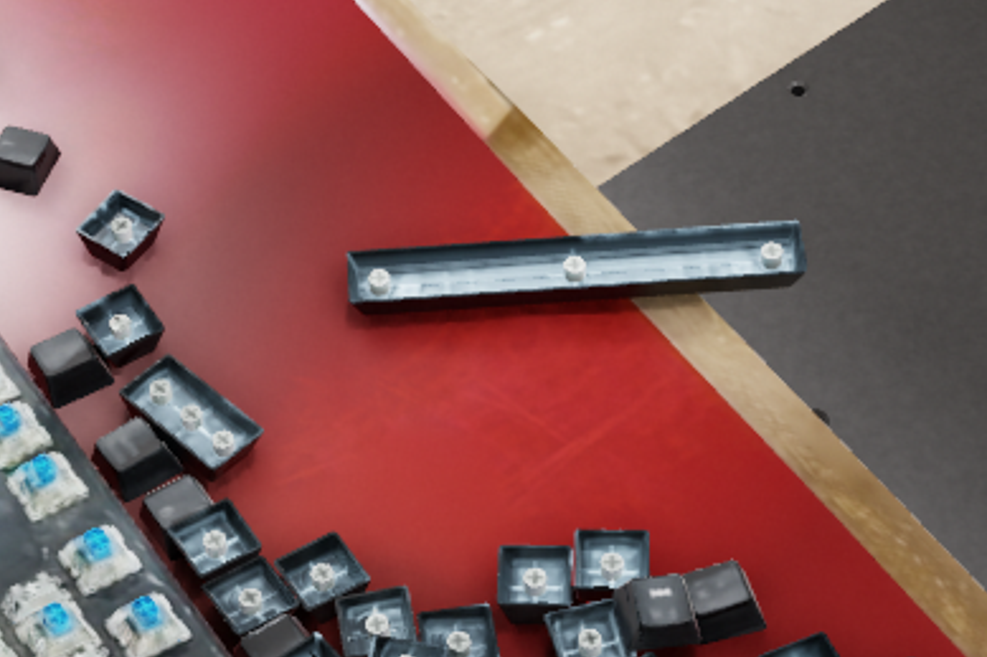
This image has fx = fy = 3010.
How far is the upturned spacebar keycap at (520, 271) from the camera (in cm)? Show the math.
Physical span ≈ 12.0 cm
Edge pixels: (347, 283), (804, 253)
Span in the image = √((804 - 347)² + (283 - 253)²) = 458 px
Distance from the camera = focal length · physical span / span in the image = 3010 · 12.0 / 458 = 78.9 cm
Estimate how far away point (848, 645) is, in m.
0.717
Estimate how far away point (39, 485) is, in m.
0.743
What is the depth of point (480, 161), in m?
0.826
